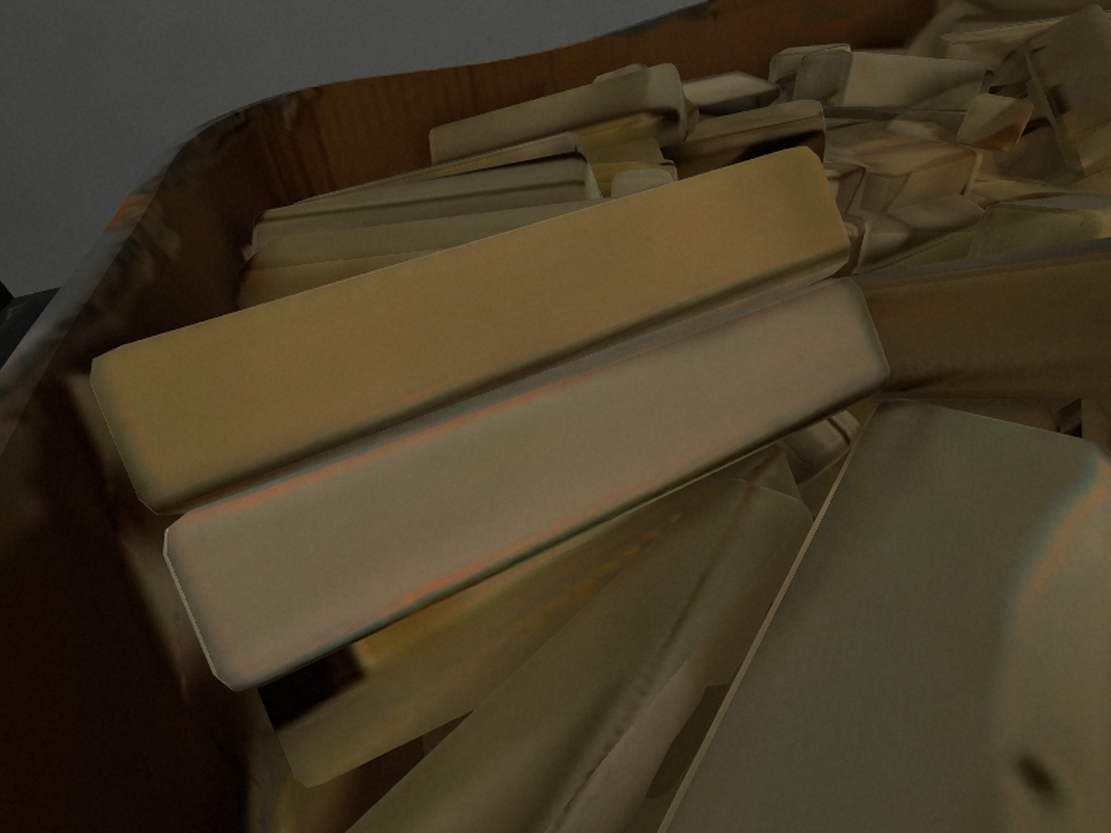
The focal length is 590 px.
(1) What is the longest dimension of the pale wooden block at 521,488 (centimeters)? No need to be exact. Say it as you would aloud.
Solution: eleven centimetres
(2) Before I pick it up, is the pale wooden block at 521,488 wider than 5 centimetres?
Solution: no
(3) What's the distance from my viewpoint to the pale wooden block at 521,488 (centimeters)? No need to be exact. Say it as you would aloud.
Solution: eight centimetres
